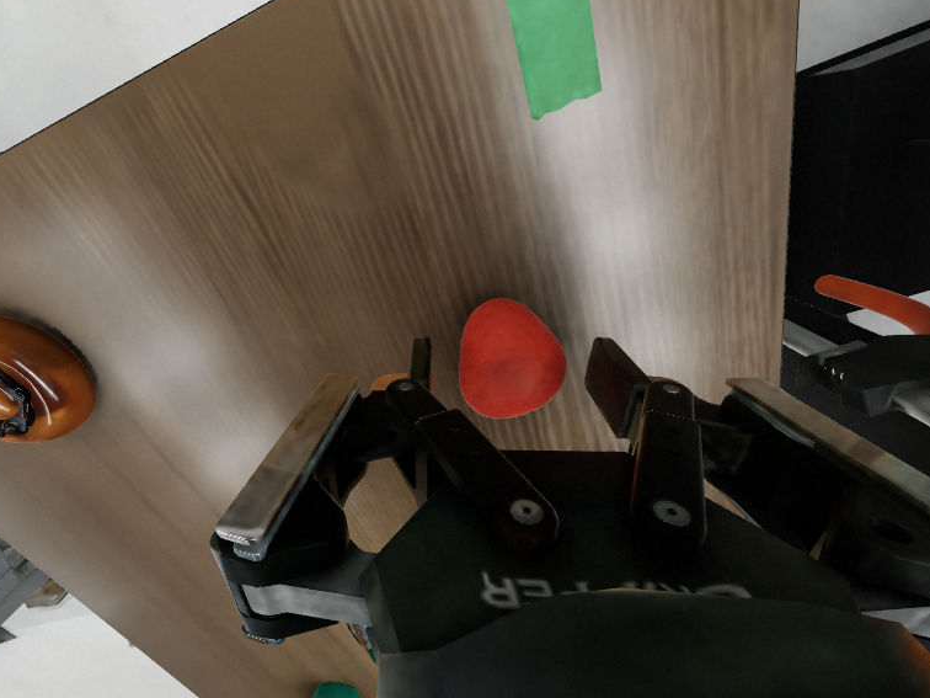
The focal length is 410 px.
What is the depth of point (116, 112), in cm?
14.7
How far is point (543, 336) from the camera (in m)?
0.148
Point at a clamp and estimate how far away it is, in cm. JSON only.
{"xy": [908, 361], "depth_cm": 23.8}
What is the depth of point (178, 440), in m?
0.220
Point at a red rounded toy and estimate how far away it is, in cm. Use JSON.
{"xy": [506, 377], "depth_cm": 14.6}
